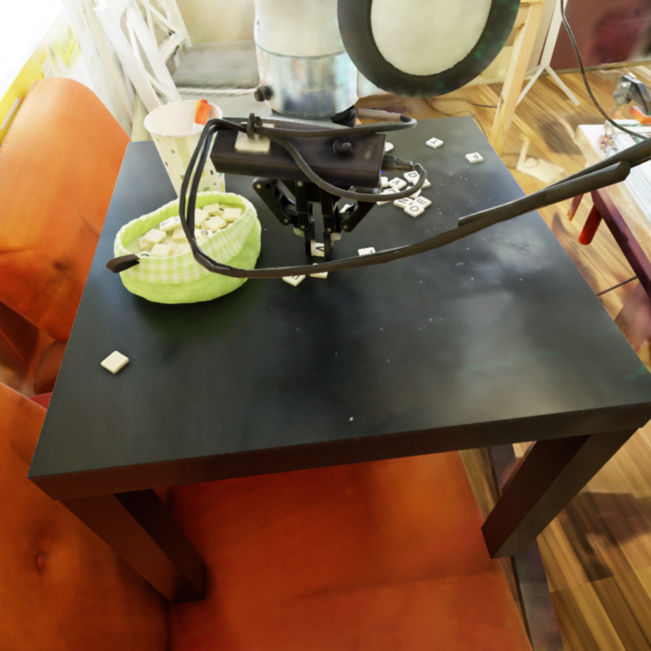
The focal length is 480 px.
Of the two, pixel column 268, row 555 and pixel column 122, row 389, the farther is pixel column 268, row 555.
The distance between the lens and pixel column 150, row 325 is 49 centimetres.
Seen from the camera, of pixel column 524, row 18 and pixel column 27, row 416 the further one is pixel column 524, row 18.
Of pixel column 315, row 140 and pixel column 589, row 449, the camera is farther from pixel column 589, row 449.
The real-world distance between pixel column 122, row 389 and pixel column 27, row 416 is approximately 25 centimetres.
